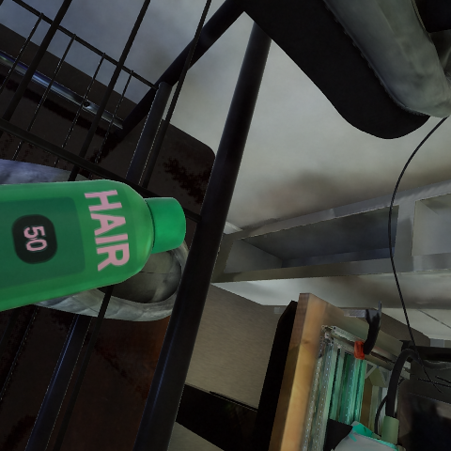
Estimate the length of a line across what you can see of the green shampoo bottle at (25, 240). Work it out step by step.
Physical size ≈ 3.9 cm
Edge pixels: (22, 183), (30, 304)
Size in pixels = √((30 - 22)² + (304 - 183)²) = 121 px
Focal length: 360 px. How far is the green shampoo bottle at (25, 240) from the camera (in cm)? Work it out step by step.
Distance from the camera = focal length · physical size / size in pixels = 360 · 3.9 / 121 = 11.6 cm
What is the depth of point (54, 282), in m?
0.11
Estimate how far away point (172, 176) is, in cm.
53.8
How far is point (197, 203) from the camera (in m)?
0.56
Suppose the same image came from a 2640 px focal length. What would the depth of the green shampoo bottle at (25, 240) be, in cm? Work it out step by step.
Distance from the camera = focal length · physical size / size in pixels = 2640 · 3.9 / 121 = 85.1 cm
